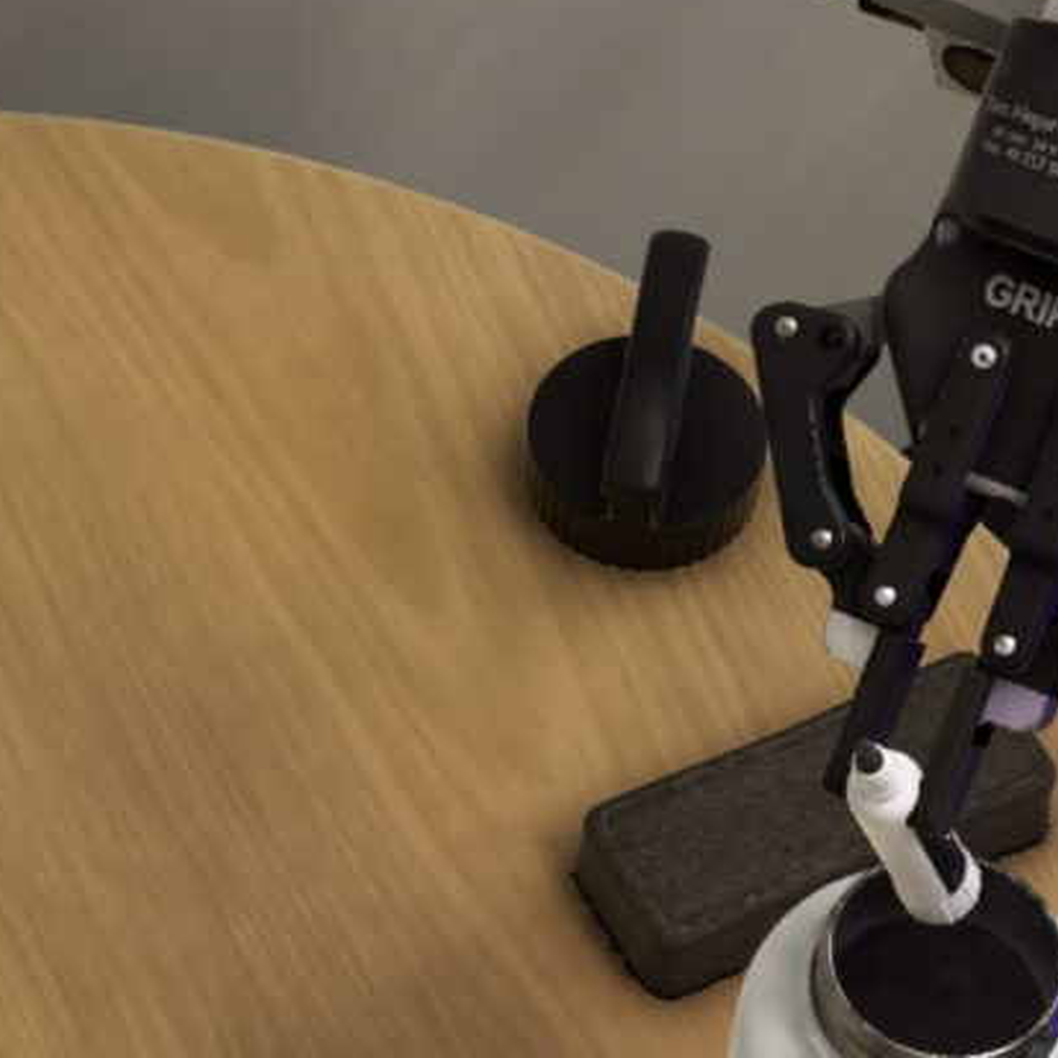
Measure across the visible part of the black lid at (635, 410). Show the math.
Actual size ~ 6.7 cm
Edge pixels: (522, 447), (741, 376)
Size in pixels = sqrt((741 - 522)**2 + (447 - 376)**2) = 230 px
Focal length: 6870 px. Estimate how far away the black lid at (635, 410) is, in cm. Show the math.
Distance from the camera = focal length * actual size / size in pixels = 6870 * 6.7 / 230 = 200.1 cm
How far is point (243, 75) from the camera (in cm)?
225.2
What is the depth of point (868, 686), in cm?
150.8
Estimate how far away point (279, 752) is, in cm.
188.5
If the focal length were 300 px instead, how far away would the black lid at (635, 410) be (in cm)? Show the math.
Distance from the camera = focal length * actual size / size in pixels = 300 * 6.7 / 230 = 8.7 cm
